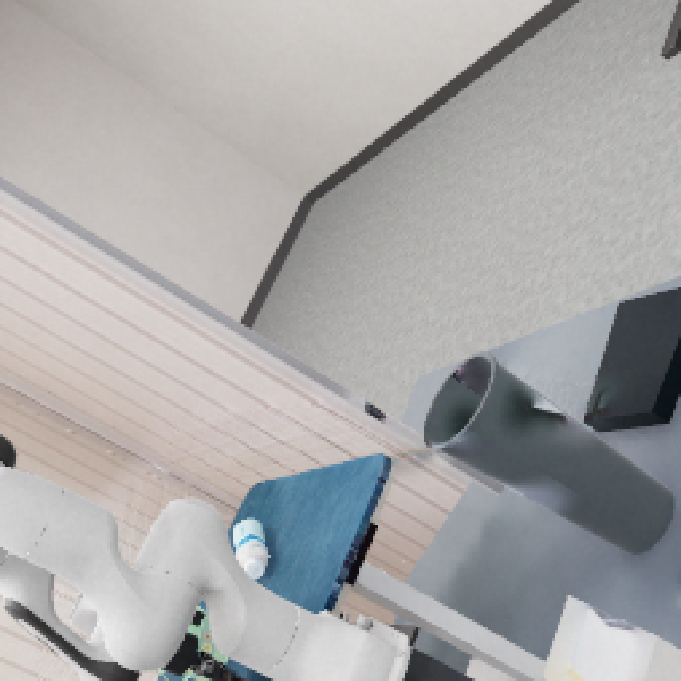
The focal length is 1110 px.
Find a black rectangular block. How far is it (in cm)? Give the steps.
Pixel: (639, 331)
Opposite edges: (619, 428), (671, 289)
Apparent size = √((671 - 619)² + (428 - 289)²) = 148 px
Real size ≈ 39.5 cm
Distance from the camera = focal length × real size / apparent size = 1110 × 39.5 / 148 = 296.2 cm
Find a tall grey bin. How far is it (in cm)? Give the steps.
Pixel: (575, 475)
Opposite edges: (440, 389), (672, 513)
Apparent size = √((672 - 440)² + (513 - 389)²) = 263 px
Real size ≈ 59.0 cm
Distance from the camera = focal length × real size / apparent size = 1110 × 59.0 / 263 = 249.0 cm
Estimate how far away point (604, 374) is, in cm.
296.1
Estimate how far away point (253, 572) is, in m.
2.239
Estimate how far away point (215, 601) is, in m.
1.630
